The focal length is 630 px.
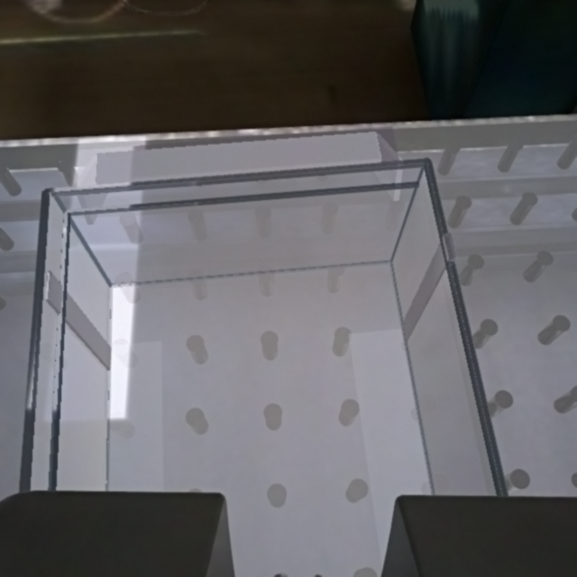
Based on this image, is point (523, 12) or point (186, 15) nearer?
point (523, 12)

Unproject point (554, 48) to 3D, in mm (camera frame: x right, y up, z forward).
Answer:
(380, 343, 892)

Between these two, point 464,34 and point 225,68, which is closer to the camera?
point 464,34

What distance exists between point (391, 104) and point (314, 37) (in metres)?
0.229

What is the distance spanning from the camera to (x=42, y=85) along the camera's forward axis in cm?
124.1

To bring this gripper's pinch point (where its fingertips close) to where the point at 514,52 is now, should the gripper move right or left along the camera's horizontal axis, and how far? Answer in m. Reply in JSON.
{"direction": "right", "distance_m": 0.321}

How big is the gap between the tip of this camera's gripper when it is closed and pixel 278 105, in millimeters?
1152

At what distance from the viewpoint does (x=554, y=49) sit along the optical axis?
894mm

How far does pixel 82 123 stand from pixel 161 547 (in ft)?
4.146

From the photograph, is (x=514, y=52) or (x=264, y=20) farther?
(x=264, y=20)

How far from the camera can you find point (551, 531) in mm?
49

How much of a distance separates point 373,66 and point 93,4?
61.1 cm

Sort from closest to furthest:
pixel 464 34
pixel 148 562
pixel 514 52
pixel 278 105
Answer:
pixel 148 562 < pixel 514 52 < pixel 464 34 < pixel 278 105

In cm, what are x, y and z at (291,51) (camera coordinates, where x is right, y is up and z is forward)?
(0.6, 48.3, 127.8)

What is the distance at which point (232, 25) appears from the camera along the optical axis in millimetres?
1307

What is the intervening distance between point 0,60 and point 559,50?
3.433 feet

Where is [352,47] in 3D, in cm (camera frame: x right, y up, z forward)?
(13.2, 49.5, 128.3)

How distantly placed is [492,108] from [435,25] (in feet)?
0.739

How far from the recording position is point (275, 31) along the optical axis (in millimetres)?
1301

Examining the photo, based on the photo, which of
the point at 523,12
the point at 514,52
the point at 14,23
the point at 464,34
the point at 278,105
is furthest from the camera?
the point at 14,23

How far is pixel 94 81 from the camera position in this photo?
124.5 cm

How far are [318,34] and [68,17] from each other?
1.734 feet

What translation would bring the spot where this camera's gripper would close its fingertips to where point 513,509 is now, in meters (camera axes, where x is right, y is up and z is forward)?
(0.016, 0.056, -0.103)

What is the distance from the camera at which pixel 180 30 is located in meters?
1.302

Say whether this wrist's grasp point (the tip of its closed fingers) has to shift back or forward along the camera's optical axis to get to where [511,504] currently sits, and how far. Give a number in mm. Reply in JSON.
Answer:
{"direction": "back", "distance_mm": 102}

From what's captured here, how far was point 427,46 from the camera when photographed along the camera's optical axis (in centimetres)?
118.0

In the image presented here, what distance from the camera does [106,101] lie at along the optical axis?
122.4 centimetres
